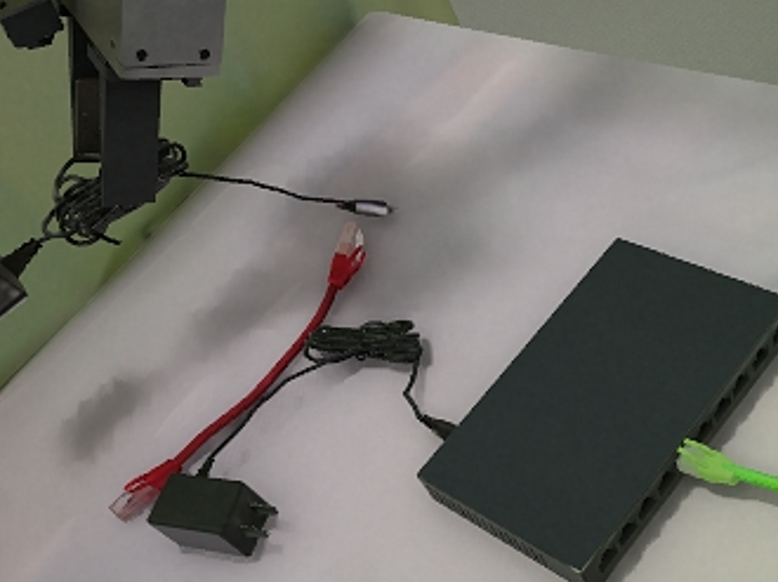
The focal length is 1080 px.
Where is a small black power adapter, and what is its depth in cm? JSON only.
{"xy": [218, 526], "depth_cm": 51.0}
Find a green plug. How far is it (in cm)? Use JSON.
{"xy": [701, 465], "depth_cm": 45.1}
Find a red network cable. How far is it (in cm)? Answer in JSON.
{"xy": [234, 413], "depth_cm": 58.0}
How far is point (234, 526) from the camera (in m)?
0.52
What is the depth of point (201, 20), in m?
0.45
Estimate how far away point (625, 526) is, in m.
0.46
